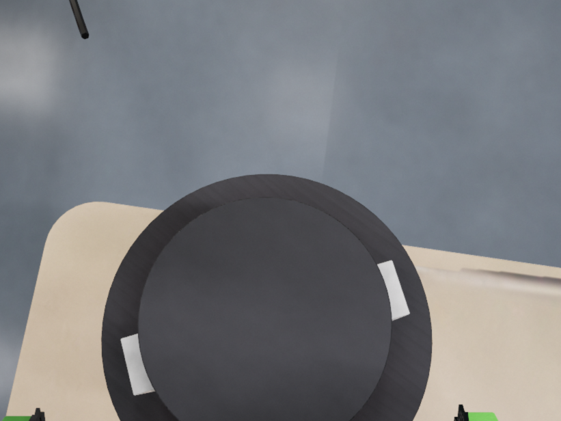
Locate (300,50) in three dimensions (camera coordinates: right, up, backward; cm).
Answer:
(4.5, 35.1, -147.7)

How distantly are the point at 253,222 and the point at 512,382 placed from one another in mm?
315

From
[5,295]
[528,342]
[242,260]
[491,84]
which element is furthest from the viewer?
[491,84]

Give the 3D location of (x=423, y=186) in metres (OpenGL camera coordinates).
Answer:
(0.300, 0.051, -1.410)

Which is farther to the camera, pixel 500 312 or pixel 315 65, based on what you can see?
pixel 315 65

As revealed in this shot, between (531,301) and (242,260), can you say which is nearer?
(242,260)

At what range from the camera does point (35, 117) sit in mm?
1434

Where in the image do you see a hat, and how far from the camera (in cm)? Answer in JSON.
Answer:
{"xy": [335, 351], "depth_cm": 18.3}

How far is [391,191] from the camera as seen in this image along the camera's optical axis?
4.616 feet

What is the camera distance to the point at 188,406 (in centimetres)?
17.9

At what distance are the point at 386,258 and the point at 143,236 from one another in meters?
0.094

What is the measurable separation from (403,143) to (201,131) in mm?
431

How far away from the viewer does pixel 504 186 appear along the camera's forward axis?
1.412 meters

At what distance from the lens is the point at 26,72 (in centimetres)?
145.8

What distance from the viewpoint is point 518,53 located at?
1.482m

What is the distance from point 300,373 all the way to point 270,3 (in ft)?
4.645

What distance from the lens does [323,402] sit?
18.0 centimetres

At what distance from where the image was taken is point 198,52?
4.835ft
